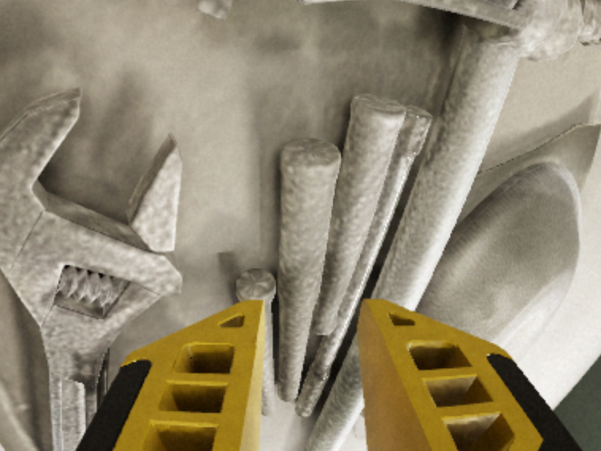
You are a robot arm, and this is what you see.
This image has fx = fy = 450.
(1) Estimate the camera's range to the tapered steel punch at (303, 232).
Solution: 15.5 centimetres.
(2) Identify whichever of the surface at (187, 450) and the silver adjustable wrench at (54, 232) lies farther from the camera.
Solution: The silver adjustable wrench at (54, 232).
(3) At what distance from the camera does the surface at (213, 164) appear?
Solution: 14.1 centimetres.
